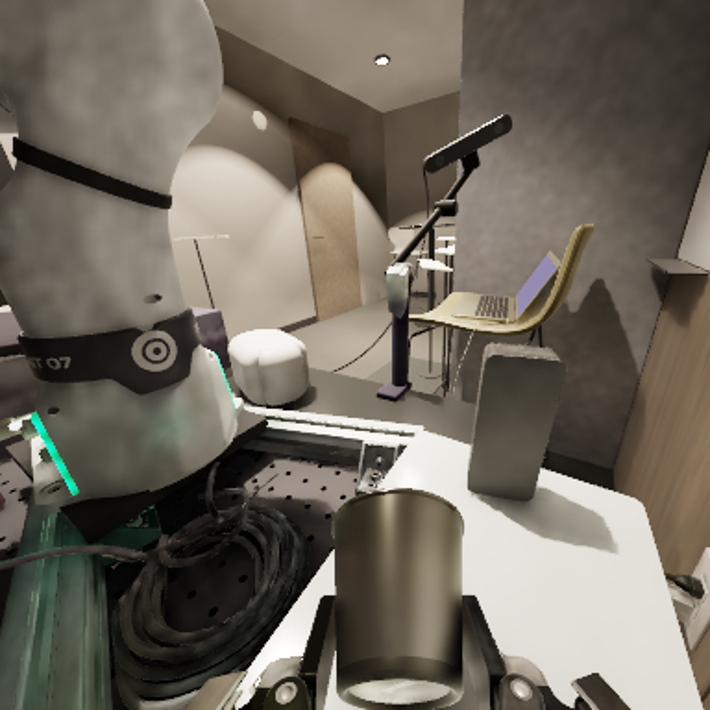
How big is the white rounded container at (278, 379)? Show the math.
Real span ≈ 12.9 cm
Edge pixels: (233, 374), (306, 359)
Apparent span = √((306 − 233)² + (374 − 359)²) = 75 px
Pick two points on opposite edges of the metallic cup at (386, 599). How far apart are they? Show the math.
Real span ≈ 5.2 cm
Edge pixels: (336, 599), (462, 599)
Apparent span = 462 − 336 = 126 px
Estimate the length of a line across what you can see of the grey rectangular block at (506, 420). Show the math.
Real span ≈ 5.3 cm
Edge pixels: (475, 415), (550, 427)
Apparent span = √((550 − 475)² + (427 − 415)²) = 76 px
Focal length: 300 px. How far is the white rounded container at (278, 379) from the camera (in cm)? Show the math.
Depth = focal length × real span / apparent span = 300 × 12.9 / 75 = 51.6 cm
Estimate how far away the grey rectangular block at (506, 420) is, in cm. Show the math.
Depth = focal length × real span / apparent span = 300 × 5.3 / 76 = 20.9 cm
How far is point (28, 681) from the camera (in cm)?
16.5
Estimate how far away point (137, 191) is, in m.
0.22
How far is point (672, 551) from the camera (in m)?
0.63
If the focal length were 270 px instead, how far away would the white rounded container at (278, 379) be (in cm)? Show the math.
Depth = focal length × real span / apparent span = 270 × 12.9 / 75 = 46.4 cm
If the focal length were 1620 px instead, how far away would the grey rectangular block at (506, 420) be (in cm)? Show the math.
Depth = focal length × real span / apparent span = 1620 × 5.3 / 76 = 113.0 cm
